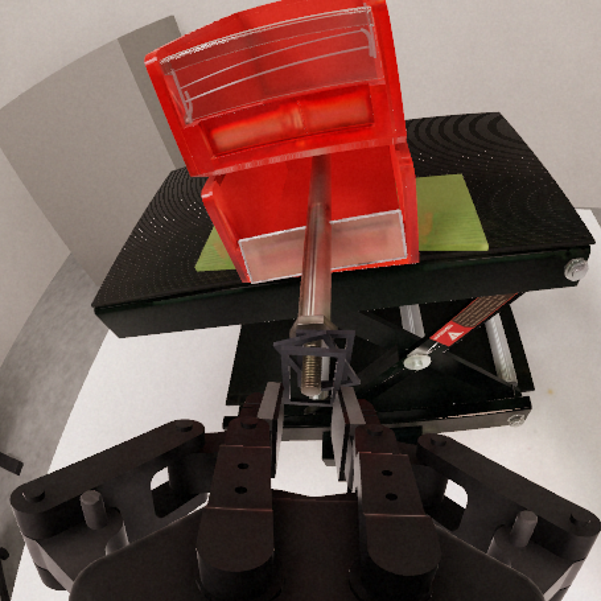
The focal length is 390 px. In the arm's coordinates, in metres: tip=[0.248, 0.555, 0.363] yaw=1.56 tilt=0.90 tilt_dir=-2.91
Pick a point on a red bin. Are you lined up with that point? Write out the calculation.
Red bin: at (272, 60)
Where the gripper would land if it went straight down: (372, 527)
Offset right in the picture ≈ 0.002 m
Offset up in the picture ≈ 0.105 m
Picture right, in the arm's axes = (cos(yaw), sin(yaw)) = (cos(1.56), sin(1.56)) = (0.011, 1.000)
Picture up, in the arm's axes = (-sin(yaw), cos(yaw)) = (-1.000, 0.011)
Move = offset right * picture right + offset up * picture up = 0.002 * (0.011, 1.000) + 0.105 * (-1.000, 0.011) = (-0.105, 0.003) m
Goal = tip + move = (0.248, 0.555) + (-0.105, 0.003) = (0.143, 0.558) m
Distance to move = sqrt((-0.105)^2 + 0.003^2) = 0.105 m
Lined up (within 0.02 m)? 0.105 >= 0.02, so no
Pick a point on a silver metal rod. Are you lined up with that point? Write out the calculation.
Silver metal rod: at (317, 225)
Where the gripper would land if it went straight down: (372, 527)
Offset right in the picture ≈ 0.005 m (measured parallel to the ground, though from here the point appears left of the landing spot)
Offset up in the picture ≈ 0.085 m
Picture right, in the arm's axes = (cos(yaw), sin(yaw)) = (cos(1.56), sin(1.56)) = (0.011, 1.000)
Picture up, in the arm's axes = (-sin(yaw), cos(yaw)) = (-1.000, 0.011)
Move = offset right * picture right + offset up * picture up = 0.005 * (0.011, 1.000) + 0.085 * (-1.000, 0.011) = (-0.085, 0.006) m
Goal = tip + move = (0.248, 0.555) + (-0.085, 0.006) = (0.163, 0.561) m
Distance to move = sqrt((-0.085)^2 + 0.006^2) = 0.085 m
Lined up (within 0.02 m)? 0.085 >= 0.02, so no
